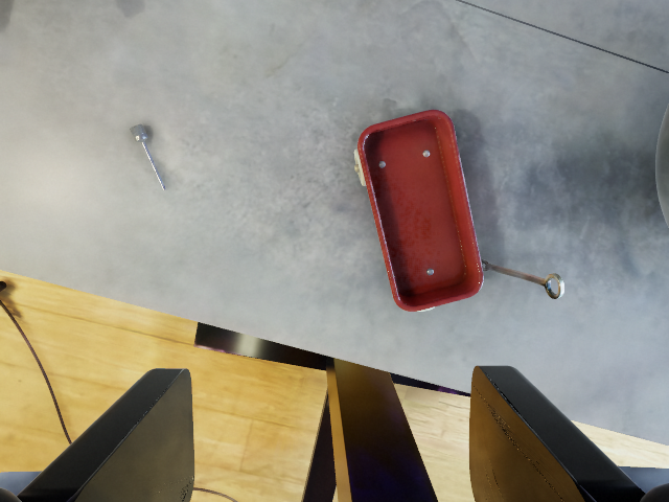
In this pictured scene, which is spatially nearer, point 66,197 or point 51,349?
point 66,197

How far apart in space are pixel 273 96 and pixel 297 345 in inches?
5.90

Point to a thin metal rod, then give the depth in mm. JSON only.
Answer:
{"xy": [136, 130], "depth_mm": 282}

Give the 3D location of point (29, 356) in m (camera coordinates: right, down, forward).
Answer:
(-0.650, 0.224, 1.087)

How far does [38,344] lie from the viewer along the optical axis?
3.552 feet

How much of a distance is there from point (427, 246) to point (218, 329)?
749 millimetres

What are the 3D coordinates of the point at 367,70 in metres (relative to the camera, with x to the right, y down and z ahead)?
(0.019, -0.102, 0.289)

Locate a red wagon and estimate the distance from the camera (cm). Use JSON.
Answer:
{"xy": [409, 217], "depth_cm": 28.0}

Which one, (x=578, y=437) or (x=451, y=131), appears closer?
(x=578, y=437)

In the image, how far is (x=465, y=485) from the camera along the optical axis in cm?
120.1

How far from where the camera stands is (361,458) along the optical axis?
0.601m

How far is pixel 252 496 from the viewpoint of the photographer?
3.861 feet

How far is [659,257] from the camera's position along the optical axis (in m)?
0.320

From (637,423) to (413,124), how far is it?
25.3cm

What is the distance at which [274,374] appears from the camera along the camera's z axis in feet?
3.686

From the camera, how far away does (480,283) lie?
271 mm

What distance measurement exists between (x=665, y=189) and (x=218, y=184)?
23.9 centimetres

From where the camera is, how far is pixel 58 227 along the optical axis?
0.974 ft

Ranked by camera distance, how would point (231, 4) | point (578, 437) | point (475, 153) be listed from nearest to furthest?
point (578, 437) < point (231, 4) < point (475, 153)
